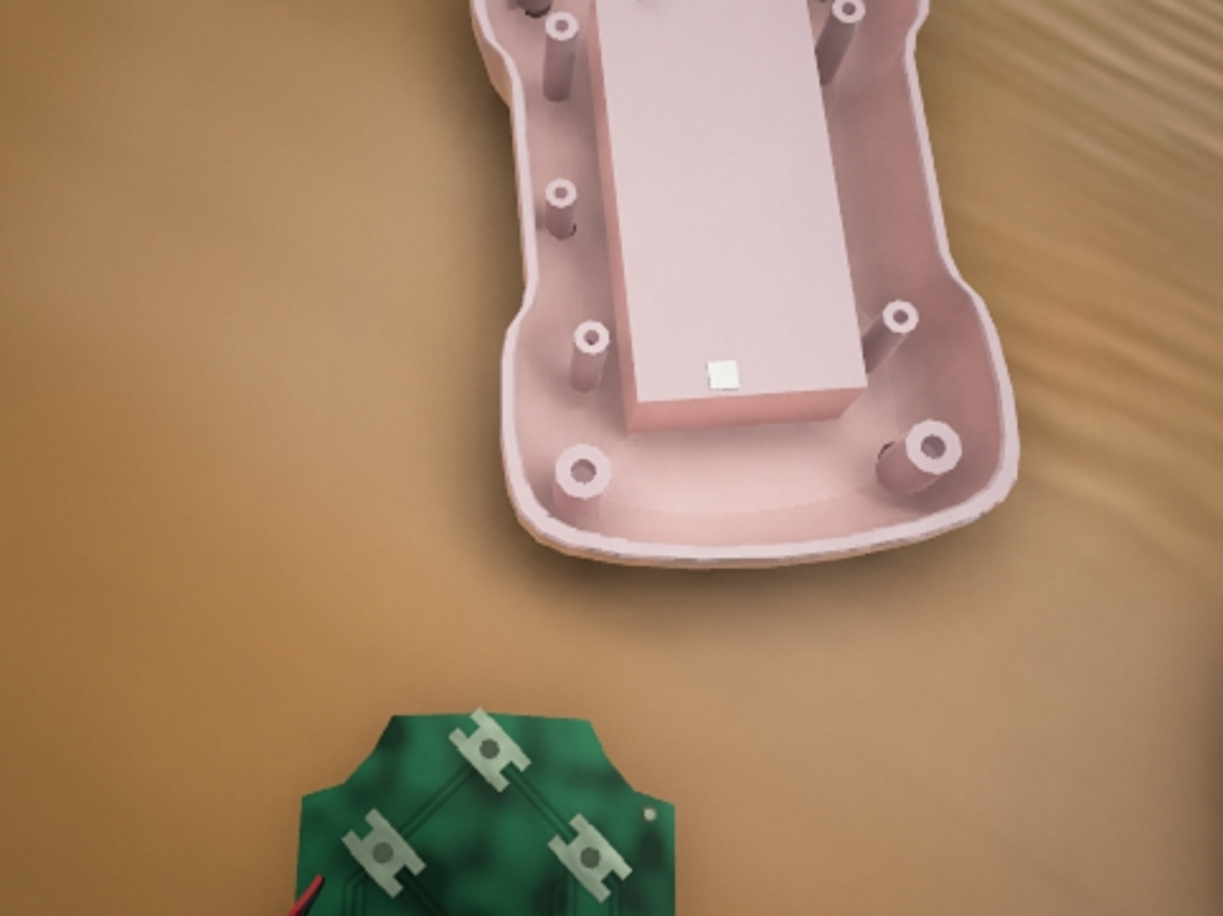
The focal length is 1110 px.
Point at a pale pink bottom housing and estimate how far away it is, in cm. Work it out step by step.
Location: (782, 262)
Edges: (525, 290), (953, 261)
Size in pixels = √((953 − 525)² + (290 − 261)²) = 429 px
Physical size ≈ 4.6 cm
Distance from the camera = focal length × physical size ÷ size in pixels = 1110 × 4.6 ÷ 429 = 11.9 cm
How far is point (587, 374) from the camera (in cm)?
12.3
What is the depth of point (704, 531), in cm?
12.4
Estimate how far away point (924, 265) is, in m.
0.123
